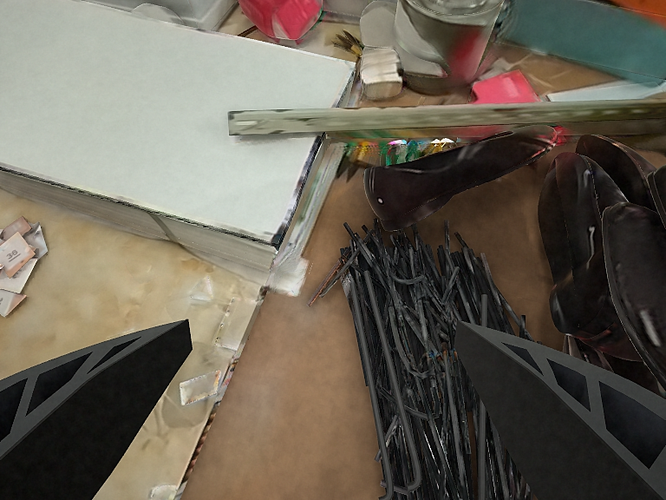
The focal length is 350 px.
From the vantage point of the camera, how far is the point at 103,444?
3.10 inches

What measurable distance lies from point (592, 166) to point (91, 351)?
0.423 meters

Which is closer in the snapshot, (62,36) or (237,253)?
(237,253)

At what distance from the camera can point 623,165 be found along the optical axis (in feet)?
1.149

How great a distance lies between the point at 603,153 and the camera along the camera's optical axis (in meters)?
0.377

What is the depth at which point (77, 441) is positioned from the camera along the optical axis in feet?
0.234

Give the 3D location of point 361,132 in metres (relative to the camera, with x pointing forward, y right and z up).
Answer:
(0.383, 0.031, 0.129)

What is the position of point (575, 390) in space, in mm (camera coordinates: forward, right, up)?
(79, 55, -32)

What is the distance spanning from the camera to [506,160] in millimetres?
352

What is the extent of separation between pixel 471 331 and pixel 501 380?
18 millimetres

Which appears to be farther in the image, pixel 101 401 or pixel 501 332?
pixel 501 332

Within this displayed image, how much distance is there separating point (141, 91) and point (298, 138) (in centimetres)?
20.2

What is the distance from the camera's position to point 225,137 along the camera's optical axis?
0.379 metres

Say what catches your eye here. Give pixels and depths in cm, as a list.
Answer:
- folded paper tag (12,257): 38.3 cm
- pale green strip (409,118): 39.3 cm

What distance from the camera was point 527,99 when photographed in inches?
19.18

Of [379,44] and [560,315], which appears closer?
[560,315]

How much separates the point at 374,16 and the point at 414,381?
50.2cm

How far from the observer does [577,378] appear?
7.8 centimetres
